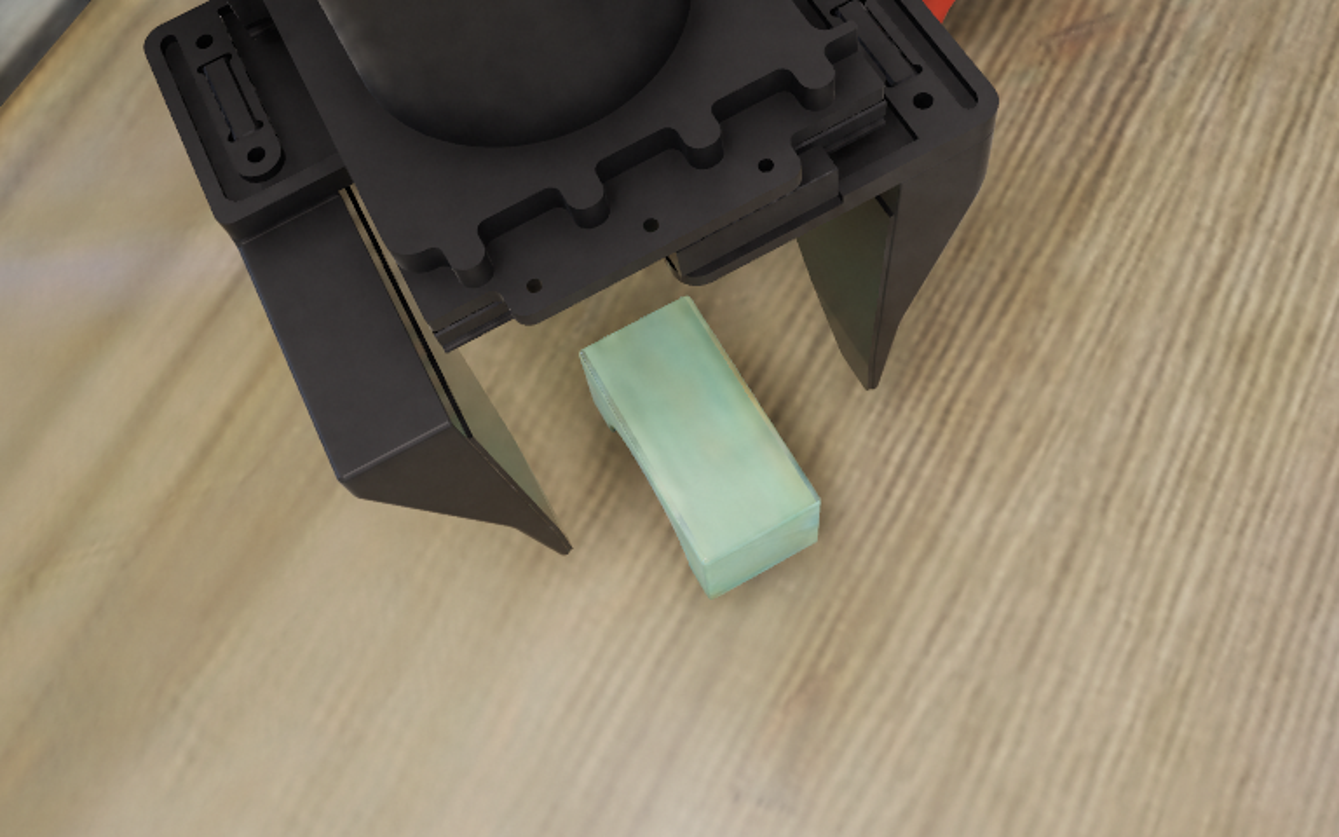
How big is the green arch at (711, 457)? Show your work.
Actual size ≈ 6.5 cm
Edges: (632, 322), (774, 565)
Apparent size = sqrt((774 - 632)^2 + (565 - 322)^2) = 281 px
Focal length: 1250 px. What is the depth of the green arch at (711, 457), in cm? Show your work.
Distance from the camera = focal length * actual size / apparent size = 1250 * 6.5 / 281 = 28.9 cm
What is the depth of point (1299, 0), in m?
0.349
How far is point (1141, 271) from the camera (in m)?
0.319
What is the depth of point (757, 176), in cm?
19.1
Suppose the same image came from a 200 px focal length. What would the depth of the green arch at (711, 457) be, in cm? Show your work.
Distance from the camera = focal length * actual size / apparent size = 200 * 6.5 / 281 = 4.6 cm
